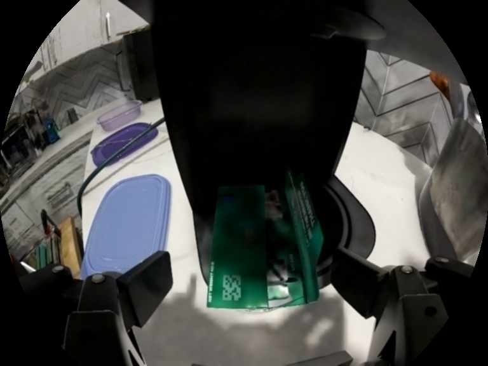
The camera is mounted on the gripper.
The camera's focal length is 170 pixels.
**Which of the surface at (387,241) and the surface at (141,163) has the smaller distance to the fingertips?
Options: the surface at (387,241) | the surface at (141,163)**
the surface at (387,241)

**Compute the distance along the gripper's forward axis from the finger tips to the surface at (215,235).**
1.2 centimetres

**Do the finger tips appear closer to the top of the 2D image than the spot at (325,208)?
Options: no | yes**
no

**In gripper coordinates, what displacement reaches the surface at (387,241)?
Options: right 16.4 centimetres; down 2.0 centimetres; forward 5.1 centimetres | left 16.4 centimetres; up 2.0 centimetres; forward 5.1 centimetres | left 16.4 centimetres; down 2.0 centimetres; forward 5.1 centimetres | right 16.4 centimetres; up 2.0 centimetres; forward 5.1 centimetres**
right 16.4 centimetres; down 2.0 centimetres; forward 5.1 centimetres

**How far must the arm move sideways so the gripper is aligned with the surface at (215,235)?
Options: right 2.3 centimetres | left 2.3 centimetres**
left 2.3 centimetres

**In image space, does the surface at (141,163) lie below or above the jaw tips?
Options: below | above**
above

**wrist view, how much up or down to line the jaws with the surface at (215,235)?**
up 1.3 centimetres

